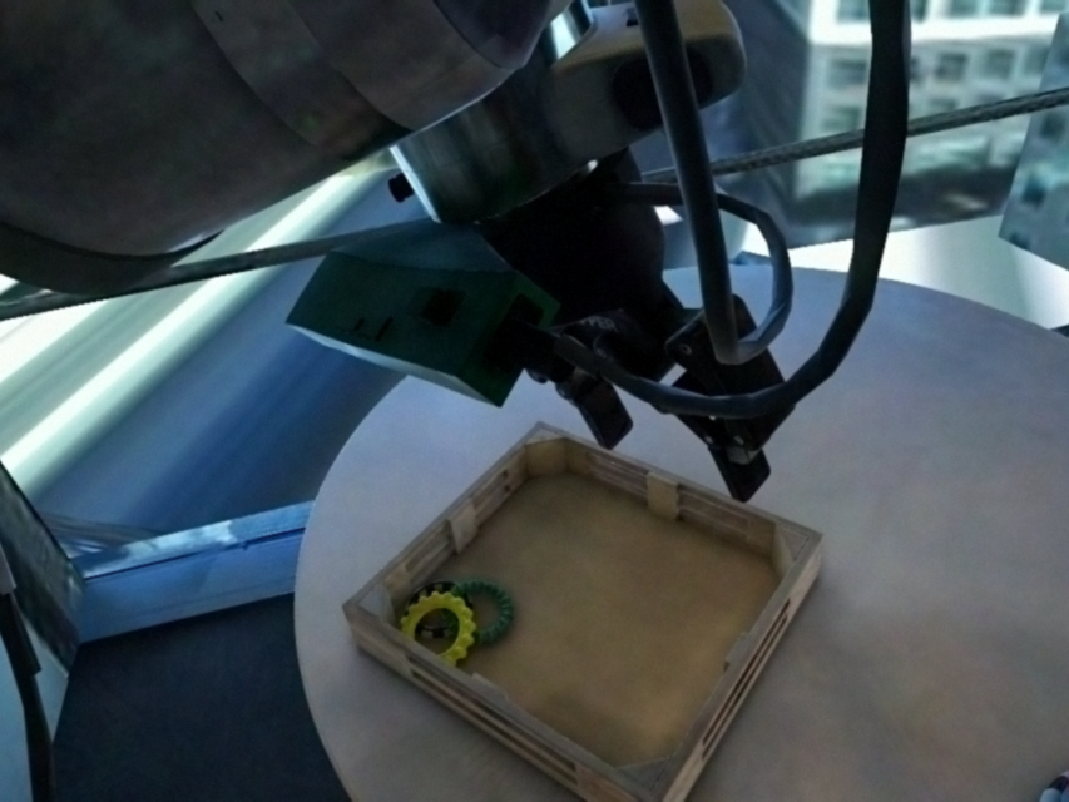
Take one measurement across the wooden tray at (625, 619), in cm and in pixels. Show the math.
Actual size ≈ 30.5 cm
Edge pixels: (442, 512), (748, 692)
Size in pixels = √((748 − 442)² + (692 − 512)²) = 355 px
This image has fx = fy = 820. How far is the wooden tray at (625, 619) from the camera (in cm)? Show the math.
Distance from the camera = focal length × actual size / size in pixels = 820 × 30.5 / 355 = 70.5 cm
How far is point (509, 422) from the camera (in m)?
0.943
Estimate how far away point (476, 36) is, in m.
0.177
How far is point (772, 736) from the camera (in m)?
0.620
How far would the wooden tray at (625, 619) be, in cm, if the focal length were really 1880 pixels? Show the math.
Distance from the camera = focal length × actual size / size in pixels = 1880 × 30.5 / 355 = 161.5 cm
